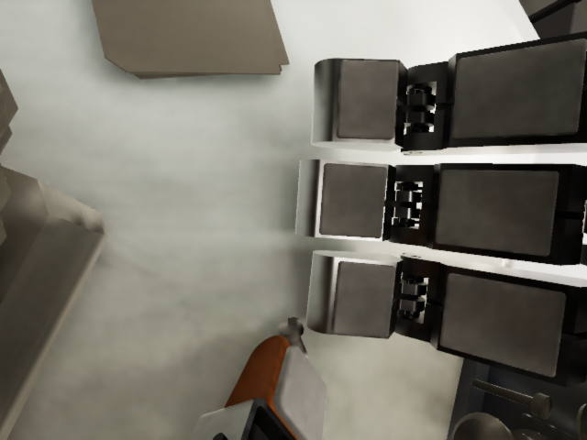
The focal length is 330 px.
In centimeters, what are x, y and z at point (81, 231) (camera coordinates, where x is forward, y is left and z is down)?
(8.1, 5.2, 0.3)

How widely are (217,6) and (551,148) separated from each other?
125 mm

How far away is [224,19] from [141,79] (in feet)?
0.128

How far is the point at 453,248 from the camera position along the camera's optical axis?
115 millimetres

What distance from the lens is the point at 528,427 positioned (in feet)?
0.487

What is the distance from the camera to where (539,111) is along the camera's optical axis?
96 millimetres

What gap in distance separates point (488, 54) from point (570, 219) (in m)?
0.057

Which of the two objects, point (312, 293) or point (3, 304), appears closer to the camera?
point (3, 304)

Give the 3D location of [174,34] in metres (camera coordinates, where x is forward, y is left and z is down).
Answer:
(0.110, 0.040, -0.063)

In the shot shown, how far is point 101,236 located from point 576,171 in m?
0.142

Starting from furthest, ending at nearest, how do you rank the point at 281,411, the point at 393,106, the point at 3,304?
the point at 393,106 → the point at 281,411 → the point at 3,304

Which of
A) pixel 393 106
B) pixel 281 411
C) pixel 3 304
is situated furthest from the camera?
pixel 393 106

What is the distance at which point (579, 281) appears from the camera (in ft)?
0.352

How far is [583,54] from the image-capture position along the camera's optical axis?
0.297 feet

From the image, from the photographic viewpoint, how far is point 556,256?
0.100m

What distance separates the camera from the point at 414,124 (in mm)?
122

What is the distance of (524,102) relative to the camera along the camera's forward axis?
9.8 centimetres

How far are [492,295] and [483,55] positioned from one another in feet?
0.253

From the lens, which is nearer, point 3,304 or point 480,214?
point 3,304

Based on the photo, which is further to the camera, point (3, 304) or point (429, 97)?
point (429, 97)

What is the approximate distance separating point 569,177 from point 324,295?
8.5 centimetres

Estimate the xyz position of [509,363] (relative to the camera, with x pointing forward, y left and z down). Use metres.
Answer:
(0.104, -0.069, 0.046)

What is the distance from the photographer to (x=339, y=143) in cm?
11.9
